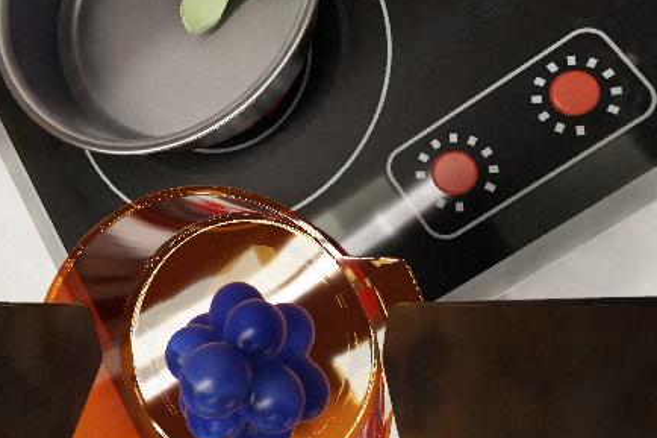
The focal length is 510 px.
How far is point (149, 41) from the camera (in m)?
0.168
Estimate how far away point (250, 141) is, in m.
0.157
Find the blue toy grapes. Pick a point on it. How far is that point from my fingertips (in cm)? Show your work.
Where the fingertips would meet: at (240, 330), depth ≈ 8.2 cm
Blue toy grapes: at (261, 350), depth ≈ 12.5 cm
Ahead = object depth - fingertip depth = 12.5 - 8.2 = 4.3 cm
Right of the fingertips ≈ 0.2 cm
Down from the fingertips ≈ 1.7 cm
Distance = sqrt(ahead^2 + right^2 + down^2) = sqrt(4.3^2 + 0.2^2 + 1.7^2) = 4.6 cm
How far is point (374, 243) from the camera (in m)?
0.145
